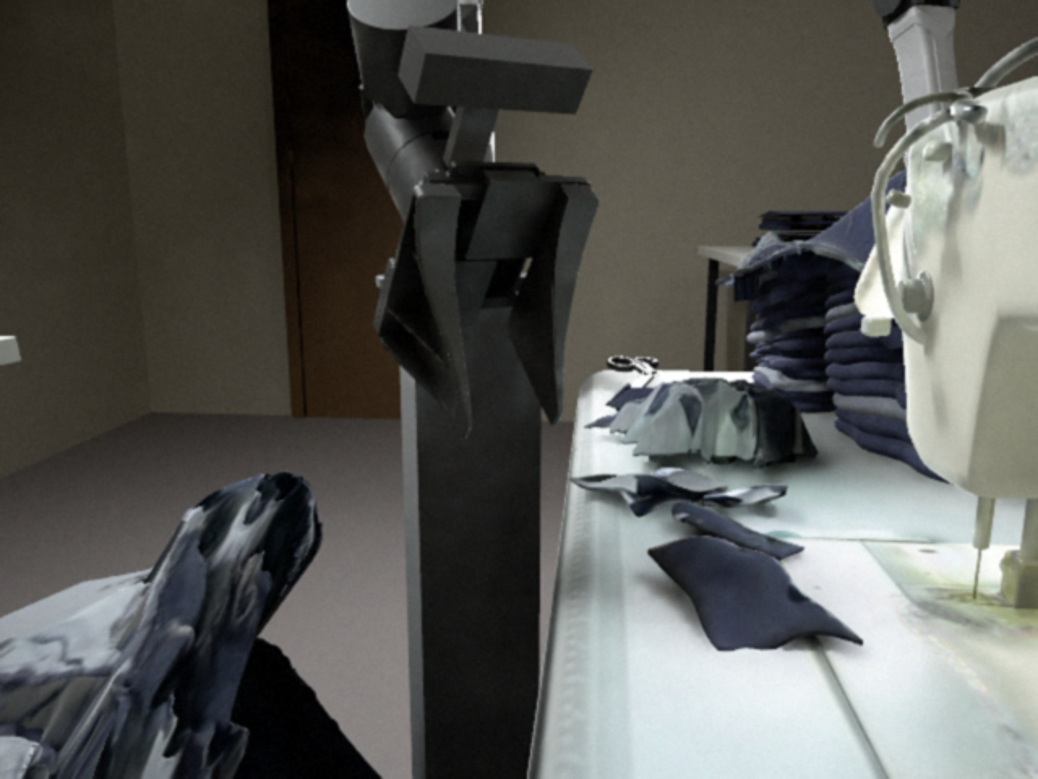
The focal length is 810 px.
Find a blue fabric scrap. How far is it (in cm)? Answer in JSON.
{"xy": [690, 513], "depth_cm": 46.3}
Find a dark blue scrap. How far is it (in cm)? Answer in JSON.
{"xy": [766, 606], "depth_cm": 35.6}
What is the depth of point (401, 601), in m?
2.101
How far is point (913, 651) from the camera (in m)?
0.335
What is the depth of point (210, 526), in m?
0.845
